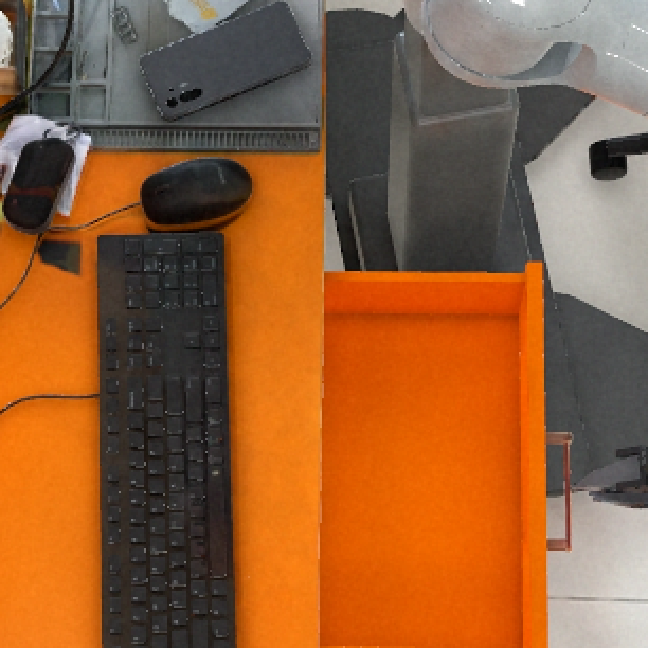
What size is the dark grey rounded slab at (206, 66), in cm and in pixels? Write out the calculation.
True size ≈ 16.5 cm
Edges: (150, 89), (300, 29)
Apparent size = sqrt((300 - 150)^2 + (89 - 29)^2) = 162 px
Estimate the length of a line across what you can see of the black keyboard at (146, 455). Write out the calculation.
True size ≈ 12.6 cm
Edges: (100, 456), (230, 454)
Apparent size = sqrt((230 - 100)^2 + (456 - 454)^2) = 130 px
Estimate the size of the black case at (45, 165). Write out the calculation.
True size ≈ 11.8 cm
Edges: (21, 232), (59, 127)
Apparent size = sqrt((59 - 21)^2 + (232 - 127)^2) = 112 px
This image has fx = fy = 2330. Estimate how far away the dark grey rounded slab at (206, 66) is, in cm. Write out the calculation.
Distance from the camera = focal length * true size / apparent size = 2330 * 16.5 / 162 = 237.3 cm
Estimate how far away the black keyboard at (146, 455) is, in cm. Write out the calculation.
Distance from the camera = focal length * true size / apparent size = 2330 * 12.6 / 130 = 225.8 cm
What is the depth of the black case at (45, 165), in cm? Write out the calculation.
Distance from the camera = focal length * true size / apparent size = 2330 * 11.8 / 112 = 245.5 cm
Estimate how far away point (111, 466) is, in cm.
223.2
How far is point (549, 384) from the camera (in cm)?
299.1
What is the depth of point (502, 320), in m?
2.423
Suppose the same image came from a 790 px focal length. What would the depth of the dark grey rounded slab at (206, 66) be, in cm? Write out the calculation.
Distance from the camera = focal length * true size / apparent size = 790 * 16.5 / 162 = 80.5 cm
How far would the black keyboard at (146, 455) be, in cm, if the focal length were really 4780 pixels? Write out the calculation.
Distance from the camera = focal length * true size / apparent size = 4780 * 12.6 / 130 = 463.3 cm
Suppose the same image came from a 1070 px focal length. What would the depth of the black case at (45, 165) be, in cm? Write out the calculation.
Distance from the camera = focal length * true size / apparent size = 1070 * 11.8 / 112 = 112.7 cm
